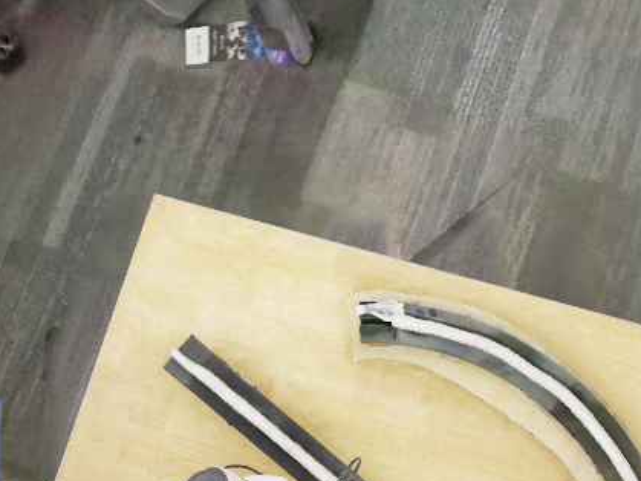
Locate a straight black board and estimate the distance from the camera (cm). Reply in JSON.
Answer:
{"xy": [208, 357], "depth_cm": 246.1}

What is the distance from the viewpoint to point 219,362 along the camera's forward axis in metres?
2.455

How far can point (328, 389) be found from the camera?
2477 millimetres

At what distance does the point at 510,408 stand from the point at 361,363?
0.833 ft

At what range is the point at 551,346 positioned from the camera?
2.439 metres

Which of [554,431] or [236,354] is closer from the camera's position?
[554,431]

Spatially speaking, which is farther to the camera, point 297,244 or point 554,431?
point 297,244

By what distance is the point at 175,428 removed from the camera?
2499 millimetres

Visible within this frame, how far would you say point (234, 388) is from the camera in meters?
2.441

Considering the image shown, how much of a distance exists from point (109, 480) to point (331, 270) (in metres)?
0.485

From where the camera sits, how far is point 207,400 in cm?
244.4

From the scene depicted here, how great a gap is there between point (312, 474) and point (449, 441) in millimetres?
218

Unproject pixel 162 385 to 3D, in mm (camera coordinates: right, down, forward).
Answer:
(-253, 232, 2521)

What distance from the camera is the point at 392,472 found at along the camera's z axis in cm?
242.7

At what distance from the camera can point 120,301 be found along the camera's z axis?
2.570 m

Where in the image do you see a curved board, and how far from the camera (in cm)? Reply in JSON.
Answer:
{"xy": [471, 373], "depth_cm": 239.2}

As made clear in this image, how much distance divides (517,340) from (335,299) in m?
0.314

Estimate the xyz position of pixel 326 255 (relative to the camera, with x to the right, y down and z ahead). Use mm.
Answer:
(10, 24, 2535)
